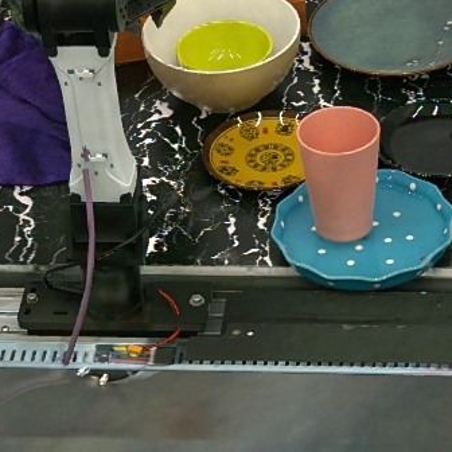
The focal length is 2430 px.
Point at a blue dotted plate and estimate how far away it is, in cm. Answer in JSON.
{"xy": [373, 257], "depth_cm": 258.1}
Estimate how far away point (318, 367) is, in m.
2.457
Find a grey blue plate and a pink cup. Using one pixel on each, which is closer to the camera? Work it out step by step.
Grey blue plate: pixel (435, 27), depth ≈ 293.8 cm
Pink cup: pixel (343, 172), depth ≈ 253.3 cm
Depths: 253.3 < 293.8
Closer to the camera: pink cup
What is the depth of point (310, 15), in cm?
299.9
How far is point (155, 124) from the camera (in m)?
2.837
